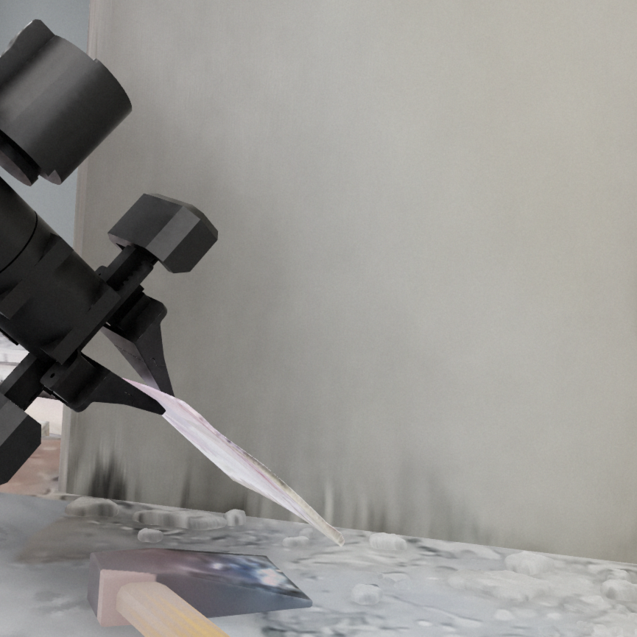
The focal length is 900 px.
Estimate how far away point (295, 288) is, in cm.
75.8
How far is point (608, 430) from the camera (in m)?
0.73
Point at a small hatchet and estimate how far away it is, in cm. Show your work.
Pixel: (157, 604)
Edges: (87, 592), (303, 592)
Apparent size = 303 - 87 = 216 px
Real size ≈ 13.4 cm
Depth = focal length * real size / apparent size = 900 * 13.4 / 216 = 55.8 cm
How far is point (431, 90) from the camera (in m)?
0.74
